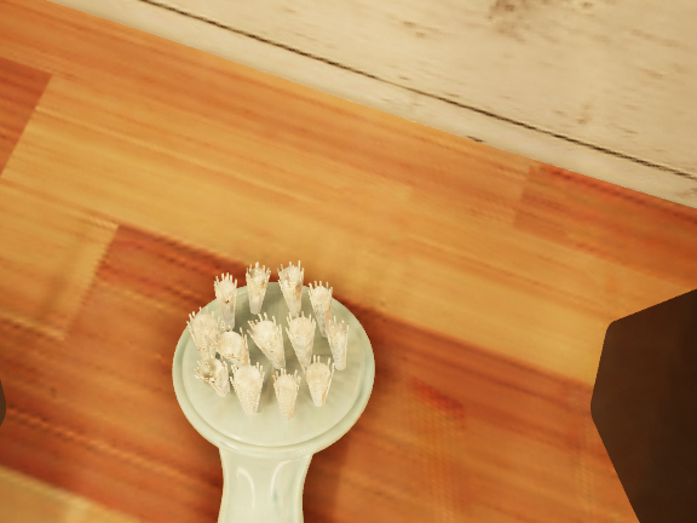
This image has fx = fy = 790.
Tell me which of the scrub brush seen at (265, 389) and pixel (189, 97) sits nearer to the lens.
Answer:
The scrub brush seen at (265, 389).
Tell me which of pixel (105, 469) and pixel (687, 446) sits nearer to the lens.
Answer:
Pixel (687, 446).
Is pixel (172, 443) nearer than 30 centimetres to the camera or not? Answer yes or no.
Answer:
Yes.
